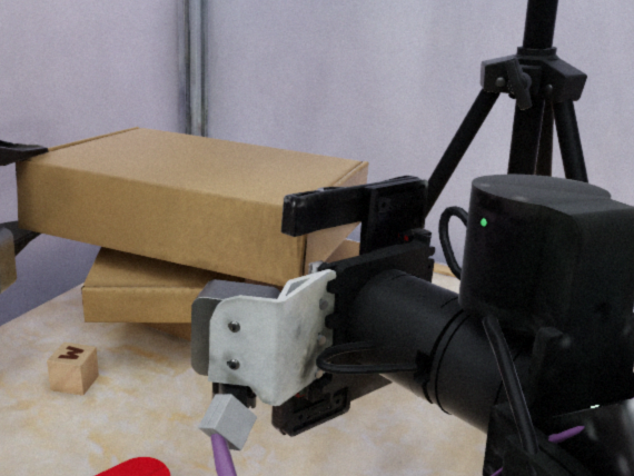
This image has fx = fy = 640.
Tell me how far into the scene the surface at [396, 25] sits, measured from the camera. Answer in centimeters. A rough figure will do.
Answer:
75 cm
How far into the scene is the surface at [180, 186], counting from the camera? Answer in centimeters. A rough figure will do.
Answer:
49 cm
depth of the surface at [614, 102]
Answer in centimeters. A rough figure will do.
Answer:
68 cm
